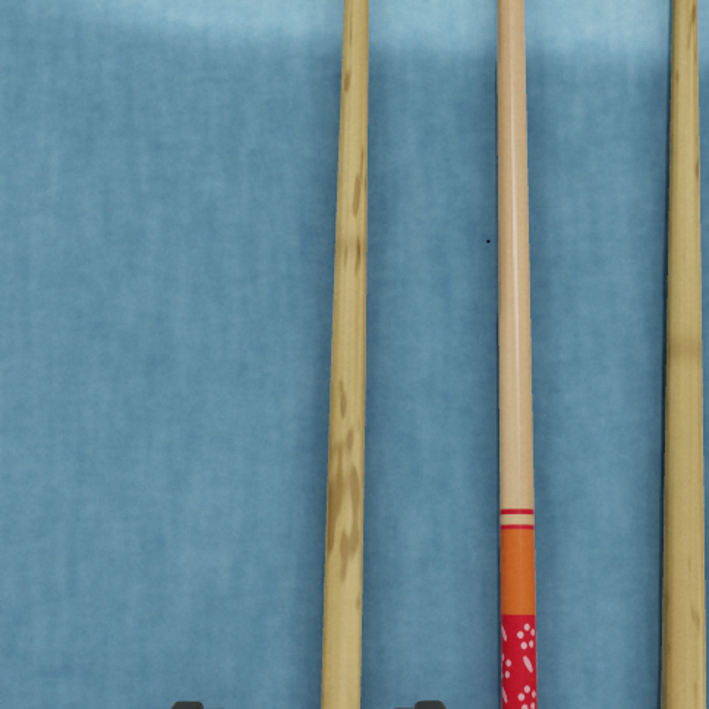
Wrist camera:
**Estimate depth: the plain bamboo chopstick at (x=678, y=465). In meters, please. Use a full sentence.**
The range from the camera to the plain bamboo chopstick at (x=678, y=465) is 0.204 meters.

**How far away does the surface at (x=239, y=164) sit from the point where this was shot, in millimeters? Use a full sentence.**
Seen from the camera, the surface at (x=239, y=164) lies at a depth of 219 millimeters.

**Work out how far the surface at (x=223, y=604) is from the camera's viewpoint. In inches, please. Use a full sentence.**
The range from the camera to the surface at (x=223, y=604) is 8.1 inches.

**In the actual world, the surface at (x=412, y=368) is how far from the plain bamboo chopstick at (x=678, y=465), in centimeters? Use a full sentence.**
distance from the surface at (x=412, y=368) to the plain bamboo chopstick at (x=678, y=465) is roughly 4.8 centimeters

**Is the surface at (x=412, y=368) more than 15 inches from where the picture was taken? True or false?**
False

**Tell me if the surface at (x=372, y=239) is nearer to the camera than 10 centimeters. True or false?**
False

